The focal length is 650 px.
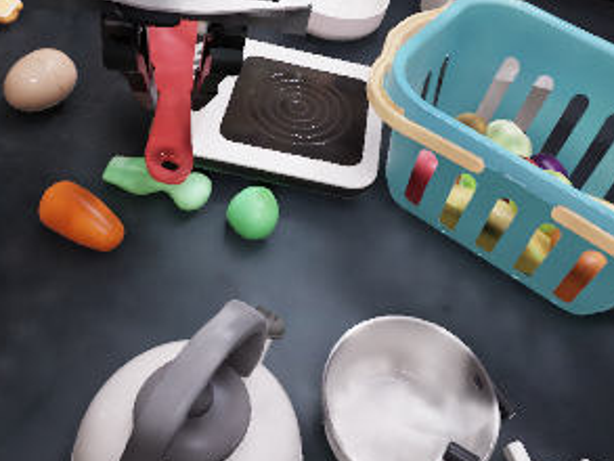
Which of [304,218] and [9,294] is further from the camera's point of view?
[304,218]

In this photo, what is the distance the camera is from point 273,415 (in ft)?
1.11

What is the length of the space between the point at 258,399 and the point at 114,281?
0.15 metres

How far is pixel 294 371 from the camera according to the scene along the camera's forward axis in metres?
0.42

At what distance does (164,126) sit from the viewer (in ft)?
1.38

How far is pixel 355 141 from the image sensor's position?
51.2cm

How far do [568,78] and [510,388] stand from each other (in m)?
0.25

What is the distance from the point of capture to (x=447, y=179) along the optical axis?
0.44 meters

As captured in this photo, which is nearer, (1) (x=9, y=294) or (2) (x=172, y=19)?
(2) (x=172, y=19)

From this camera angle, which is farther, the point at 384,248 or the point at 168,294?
the point at 384,248

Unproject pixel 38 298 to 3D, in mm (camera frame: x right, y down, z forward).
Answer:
(-172, 43, 423)

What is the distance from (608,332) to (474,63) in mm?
237

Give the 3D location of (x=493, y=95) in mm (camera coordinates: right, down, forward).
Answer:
(169, -122, 574)

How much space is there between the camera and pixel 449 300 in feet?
1.55

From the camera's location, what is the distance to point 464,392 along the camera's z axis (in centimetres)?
40.6

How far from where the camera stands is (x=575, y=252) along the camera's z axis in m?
0.41

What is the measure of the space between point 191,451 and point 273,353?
0.425ft
